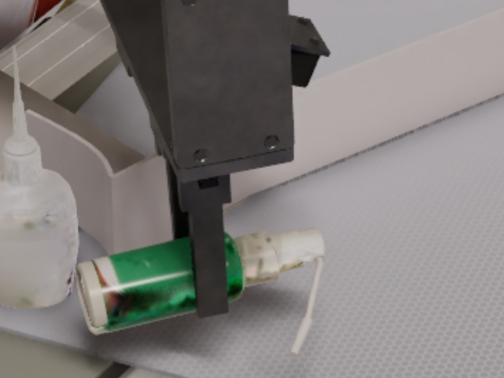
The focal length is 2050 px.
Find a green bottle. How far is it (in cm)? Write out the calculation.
Position in the image: (149, 299)
Opposite edges: (130, 250), (147, 322)
Span in the image = √((147 - 130)² + (322 - 250)²) = 74 px
True span ≈ 3.0 cm
Distance = focal length · true span / span in the image = 2050 · 3.0 / 74 = 83.1 cm
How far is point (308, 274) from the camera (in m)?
0.94
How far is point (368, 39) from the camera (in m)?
1.12
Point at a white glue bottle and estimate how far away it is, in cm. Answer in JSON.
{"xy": [39, 209], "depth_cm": 88.7}
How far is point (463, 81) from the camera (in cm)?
104.1
